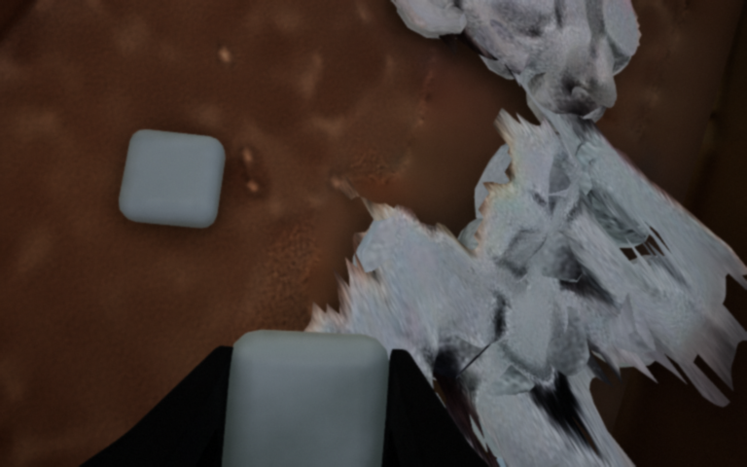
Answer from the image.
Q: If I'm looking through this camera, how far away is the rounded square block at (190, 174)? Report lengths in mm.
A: 188 mm
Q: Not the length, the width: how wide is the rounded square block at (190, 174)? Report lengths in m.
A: 0.030 m
